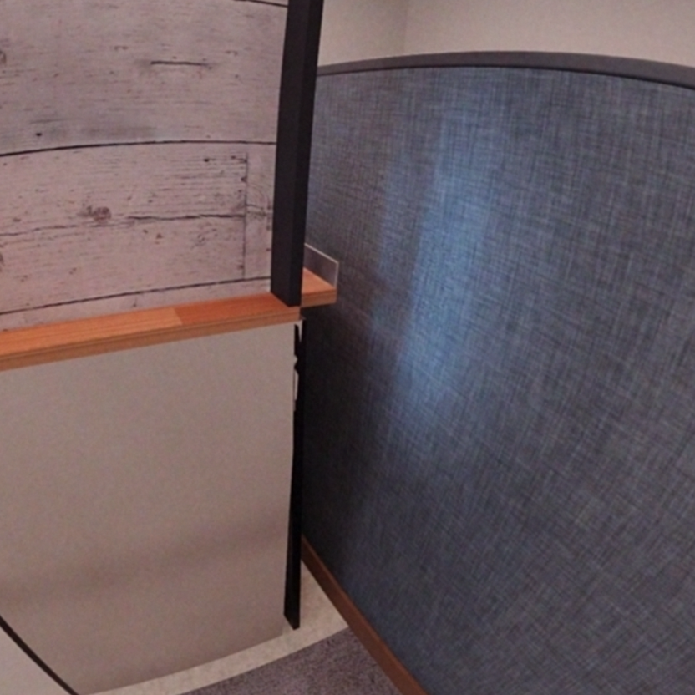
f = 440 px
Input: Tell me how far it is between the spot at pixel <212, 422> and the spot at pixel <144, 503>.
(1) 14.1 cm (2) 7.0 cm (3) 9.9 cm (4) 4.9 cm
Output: 3
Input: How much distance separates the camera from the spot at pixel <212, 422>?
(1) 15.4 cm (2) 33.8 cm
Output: 2
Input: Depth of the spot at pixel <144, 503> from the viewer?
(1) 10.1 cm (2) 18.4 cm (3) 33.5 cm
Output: 3
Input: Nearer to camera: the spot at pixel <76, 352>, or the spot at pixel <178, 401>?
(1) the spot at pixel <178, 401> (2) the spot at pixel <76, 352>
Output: 2
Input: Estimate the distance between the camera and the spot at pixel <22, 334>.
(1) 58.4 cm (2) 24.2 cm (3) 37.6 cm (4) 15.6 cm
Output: 2
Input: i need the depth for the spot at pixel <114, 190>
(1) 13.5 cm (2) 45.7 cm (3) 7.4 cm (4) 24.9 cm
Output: 4
